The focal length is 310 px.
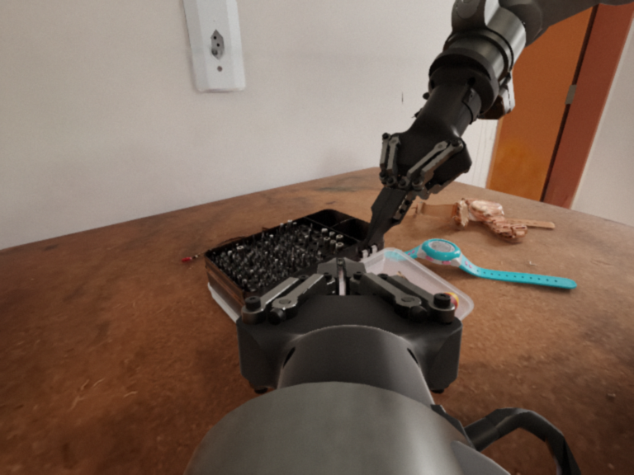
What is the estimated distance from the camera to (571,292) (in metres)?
0.289

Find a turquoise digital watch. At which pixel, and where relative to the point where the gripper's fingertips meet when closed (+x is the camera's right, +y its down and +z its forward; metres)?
[437, 251], offset (0.106, -0.004, 0.074)

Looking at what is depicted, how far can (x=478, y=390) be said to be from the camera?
203mm

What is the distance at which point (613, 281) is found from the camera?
0.301 metres

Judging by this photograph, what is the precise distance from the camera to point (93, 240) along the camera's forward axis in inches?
17.38

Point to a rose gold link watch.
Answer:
(495, 209)

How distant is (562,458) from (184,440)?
0.608 ft

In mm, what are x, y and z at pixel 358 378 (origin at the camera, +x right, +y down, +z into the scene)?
(10, 34, 76)

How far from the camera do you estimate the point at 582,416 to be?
7.28 inches

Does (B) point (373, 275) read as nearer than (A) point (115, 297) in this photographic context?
Yes

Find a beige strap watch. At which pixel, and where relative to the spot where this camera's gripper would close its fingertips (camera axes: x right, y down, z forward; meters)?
[448,210], offset (0.155, -0.053, 0.164)

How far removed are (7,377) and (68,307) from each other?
0.083 meters

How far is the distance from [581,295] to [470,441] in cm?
28.7

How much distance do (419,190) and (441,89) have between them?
4.18 inches

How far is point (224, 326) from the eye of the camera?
0.884ft

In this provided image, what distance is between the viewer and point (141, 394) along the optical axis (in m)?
0.212

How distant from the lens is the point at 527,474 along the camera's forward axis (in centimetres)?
15.9

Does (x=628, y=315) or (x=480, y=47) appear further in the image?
(x=480, y=47)

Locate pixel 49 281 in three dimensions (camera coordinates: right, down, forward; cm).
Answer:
(-30.0, 5.0, 34.8)

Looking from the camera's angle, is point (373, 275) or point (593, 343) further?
point (593, 343)
